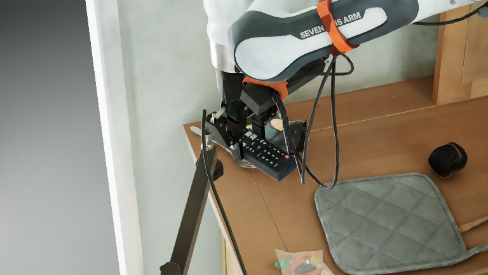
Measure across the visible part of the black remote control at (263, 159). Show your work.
Real size ≈ 4.6 cm
Endpoints: (258, 168), (273, 143)
Size in pixels = √((273 - 258)² + (168 - 143)²) = 29 px
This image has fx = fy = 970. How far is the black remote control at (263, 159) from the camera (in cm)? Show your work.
Distance from the camera = focal length · real size / size in pixels = 970 · 4.6 / 29 = 153.9 cm
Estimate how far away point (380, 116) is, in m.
1.79
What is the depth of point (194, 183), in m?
1.19
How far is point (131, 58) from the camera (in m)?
1.67
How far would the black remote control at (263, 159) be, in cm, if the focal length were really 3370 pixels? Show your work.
Distance from the camera = focal length · real size / size in pixels = 3370 · 4.6 / 29 = 534.6 cm
